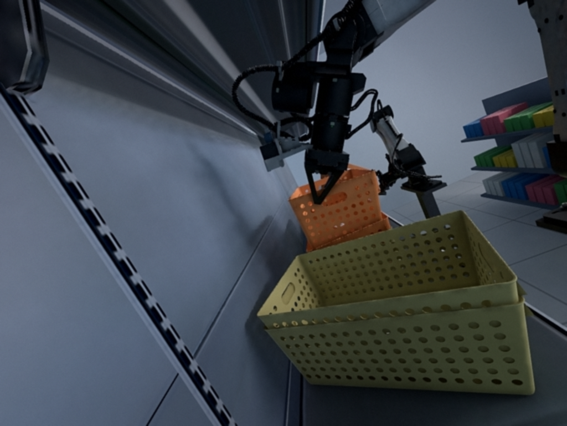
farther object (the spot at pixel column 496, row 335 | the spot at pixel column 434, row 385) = the spot at pixel column 434, row 385
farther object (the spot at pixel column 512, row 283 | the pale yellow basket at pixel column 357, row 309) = the pale yellow basket at pixel column 357, row 309
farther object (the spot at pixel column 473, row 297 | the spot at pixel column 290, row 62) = the spot at pixel column 290, row 62
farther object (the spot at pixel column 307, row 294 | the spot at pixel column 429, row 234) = the spot at pixel column 307, row 294
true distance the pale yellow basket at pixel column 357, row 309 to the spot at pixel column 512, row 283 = 13.0 centimetres
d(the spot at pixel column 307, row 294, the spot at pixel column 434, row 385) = 22.1 centimetres
